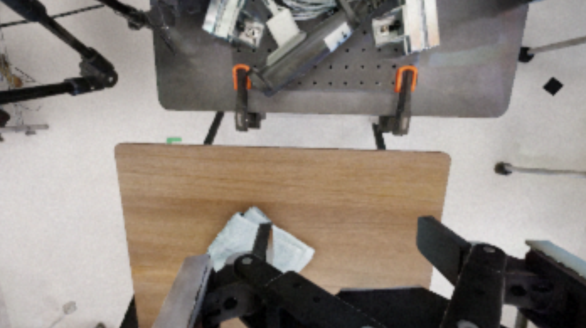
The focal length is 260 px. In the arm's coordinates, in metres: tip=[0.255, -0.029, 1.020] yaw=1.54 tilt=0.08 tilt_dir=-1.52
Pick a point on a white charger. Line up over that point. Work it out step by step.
White charger: at (282, 24)
Spot straight below the gripper: (313, 123)
Offset right in the image ≈ -0.056 m
Offset up in the image ≈ 0.196 m
Image right, in the arm's axes = (cos(yaw), sin(yaw)) = (cos(1.54), sin(1.54)) = (0.031, 1.000)
Image up, in the arm's axes = (-sin(yaw), cos(yaw)) = (-1.000, 0.031)
Move = offset right × image right + offset up × image up = -0.056 × (0.031, 1.000) + 0.196 × (-1.000, 0.031) = (-0.198, -0.050) m
New position = tip + move = (0.255, -0.029) + (-0.198, -0.050) = (0.057, -0.079) m
Distance to move = √((-0.198)² + (-0.050)²) = 0.204 m
Lined up to begin with (within 0.02 m)? 0.204 ≥ 0.02, so no
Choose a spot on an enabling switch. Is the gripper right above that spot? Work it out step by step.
Enabling switch: at (293, 49)
Spot straight below the gripper: (313, 123)
Offset right in the image ≈ -0.039 m
Offset up in the image ≈ 0.157 m
Image right, in the arm's axes = (cos(yaw), sin(yaw)) = (cos(1.54), sin(1.54)) = (0.031, 1.000)
Image up, in the arm's axes = (-sin(yaw), cos(yaw)) = (-1.000, 0.031)
Move = offset right × image right + offset up × image up = -0.039 × (0.031, 1.000) + 0.157 × (-1.000, 0.031) = (-0.158, -0.034) m
New position = tip + move = (0.255, -0.029) + (-0.158, -0.034) = (0.097, -0.063) m
Distance to move = √((-0.158)² + (-0.034)²) = 0.162 m
Lined up (within 0.02 m)? 0.162 ≥ 0.02, so no
